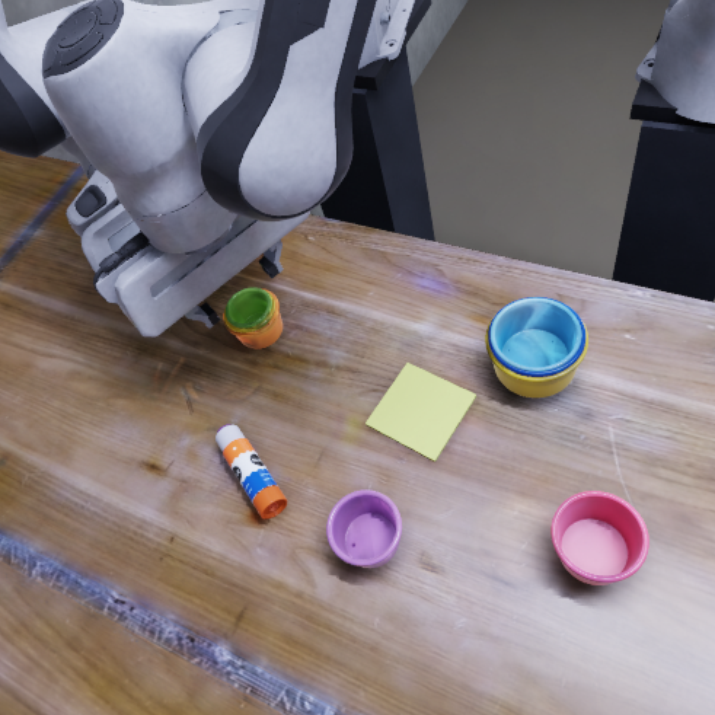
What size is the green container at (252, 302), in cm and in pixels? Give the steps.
Real size ≈ 5.0 cm
Edge pixels: (232, 324), (265, 291)
Size in pixels = √((265 − 232)² + (324 − 291)²) = 47 px
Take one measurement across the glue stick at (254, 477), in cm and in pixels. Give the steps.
Real size ≈ 10.1 cm
Edge pixels: (221, 426), (278, 514)
Size in pixels = √((278 − 221)² + (514 − 426)²) = 105 px
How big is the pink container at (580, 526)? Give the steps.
Real size ≈ 6.8 cm
Edge pixels: (585, 492), (615, 582)
Size in pixels = √((615 − 585)² + (582 − 492)²) = 95 px
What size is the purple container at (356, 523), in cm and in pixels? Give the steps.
Real size ≈ 6.2 cm
Edge pixels: (356, 564), (372, 490)
Size in pixels = √((372 − 356)² + (564 − 490)²) = 76 px
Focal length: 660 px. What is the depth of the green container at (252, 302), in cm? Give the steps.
Distance = focal length × real size / size in pixels = 660 × 5.0 / 47 = 70.2 cm
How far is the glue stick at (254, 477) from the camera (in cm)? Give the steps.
Distance = focal length × real size / size in pixels = 660 × 10.1 / 105 = 63.5 cm
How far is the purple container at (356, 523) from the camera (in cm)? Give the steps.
Distance = focal length × real size / size in pixels = 660 × 6.2 / 76 = 53.8 cm
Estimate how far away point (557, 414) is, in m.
0.599
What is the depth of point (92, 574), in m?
0.615
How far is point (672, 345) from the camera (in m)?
0.610
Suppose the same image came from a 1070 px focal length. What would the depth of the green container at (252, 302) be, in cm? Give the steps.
Distance = focal length × real size / size in pixels = 1070 × 5.0 / 47 = 113.8 cm
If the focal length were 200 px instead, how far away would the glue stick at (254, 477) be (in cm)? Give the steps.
Distance = focal length × real size / size in pixels = 200 × 10.1 / 105 = 19.2 cm
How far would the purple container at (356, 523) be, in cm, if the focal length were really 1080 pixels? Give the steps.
Distance = focal length × real size / size in pixels = 1080 × 6.2 / 76 = 88.1 cm
